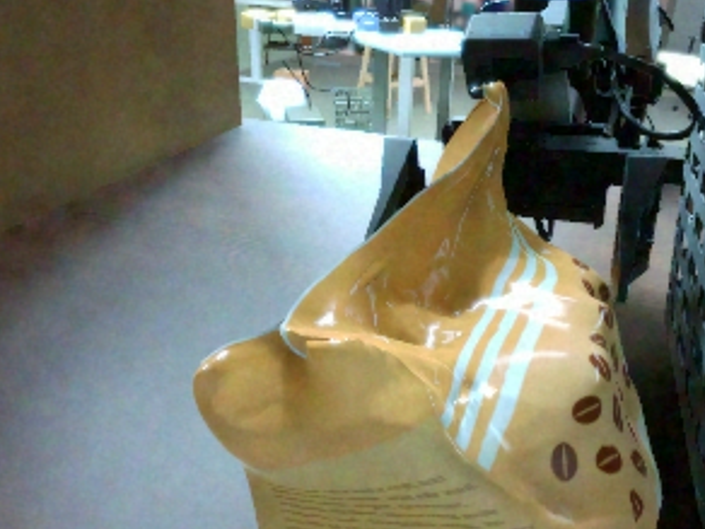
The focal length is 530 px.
Check which of the surface at <283, 194> and the surface at <100, 322> is farther from the camera.

The surface at <283, 194>

Depth check: which is nearer the camera, the surface at <455, 230> or the surface at <88, 68>?

The surface at <455, 230>

How do the surface at <54, 479> and the surface at <599, 73> compare, which is closer to the camera?

The surface at <54, 479>

